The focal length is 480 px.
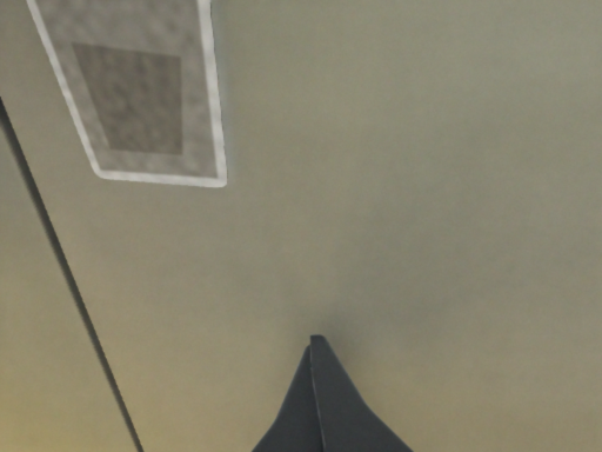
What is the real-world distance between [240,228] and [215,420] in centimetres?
7.9

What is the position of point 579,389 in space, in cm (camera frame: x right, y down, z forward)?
(5.5, 3.2, 9.6)

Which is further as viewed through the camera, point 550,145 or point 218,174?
point 218,174

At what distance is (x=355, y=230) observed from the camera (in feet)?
0.297

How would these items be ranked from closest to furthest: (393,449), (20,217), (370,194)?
(393,449), (370,194), (20,217)

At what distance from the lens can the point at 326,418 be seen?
2.77 inches

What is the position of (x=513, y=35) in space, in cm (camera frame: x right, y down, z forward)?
(2.8, -2.5, 6.4)

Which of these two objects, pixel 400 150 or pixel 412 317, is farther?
pixel 412 317

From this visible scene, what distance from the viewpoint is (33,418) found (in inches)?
7.70

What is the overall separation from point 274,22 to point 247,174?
2.8cm

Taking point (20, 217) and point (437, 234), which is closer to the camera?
point (437, 234)

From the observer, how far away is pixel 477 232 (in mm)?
83

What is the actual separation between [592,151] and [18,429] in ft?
0.776

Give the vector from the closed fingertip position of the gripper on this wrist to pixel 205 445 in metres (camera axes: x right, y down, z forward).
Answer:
(-0.036, 0.042, 0.050)

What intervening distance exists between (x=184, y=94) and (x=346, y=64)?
0.029m

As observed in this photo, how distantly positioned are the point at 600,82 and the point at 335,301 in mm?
62

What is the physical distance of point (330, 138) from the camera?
8.1 centimetres

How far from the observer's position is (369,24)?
0.069 m

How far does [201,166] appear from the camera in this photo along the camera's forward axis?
0.092 metres

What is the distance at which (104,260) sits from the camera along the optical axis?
0.120 meters

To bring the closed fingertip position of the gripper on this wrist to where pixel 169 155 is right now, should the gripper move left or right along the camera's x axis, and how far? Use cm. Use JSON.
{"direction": "left", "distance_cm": 2.9}

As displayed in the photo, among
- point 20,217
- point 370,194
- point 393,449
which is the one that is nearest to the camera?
point 393,449

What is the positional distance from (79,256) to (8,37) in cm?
5.4

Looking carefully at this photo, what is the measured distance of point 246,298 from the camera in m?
0.112

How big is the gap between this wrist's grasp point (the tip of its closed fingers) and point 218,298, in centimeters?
2.7

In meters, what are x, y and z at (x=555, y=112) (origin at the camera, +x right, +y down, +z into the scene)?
(0.036, -0.016, 0.068)

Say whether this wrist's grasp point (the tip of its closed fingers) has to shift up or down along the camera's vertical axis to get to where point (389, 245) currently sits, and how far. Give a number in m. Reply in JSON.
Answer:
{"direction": "up", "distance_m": 0.027}
